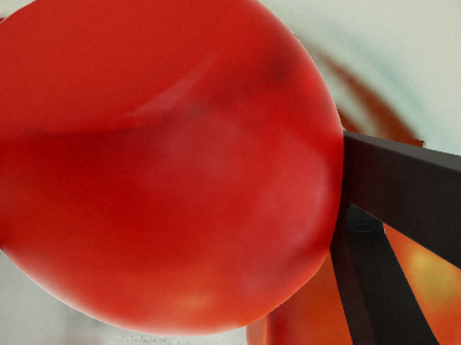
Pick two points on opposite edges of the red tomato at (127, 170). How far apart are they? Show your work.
True size ≈ 5.2 cm
Edge pixels: (4, 253), (307, 51)
Size in pixels = √((307 - 4)² + (253 - 51)²) = 364 px
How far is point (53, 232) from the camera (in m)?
0.082
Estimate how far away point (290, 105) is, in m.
0.081
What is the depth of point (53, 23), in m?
0.084
